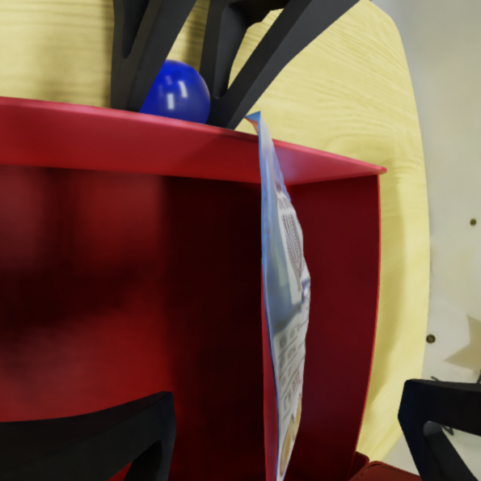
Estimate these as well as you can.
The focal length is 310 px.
Along the hand's own axes, what displacement gets it to the surface at (315, 248)? Use centimeters. right by 2.3, up by 3.6, forward by 9.0
fingertips—the surface at (147, 342) distance? Use centimeters. 7.8
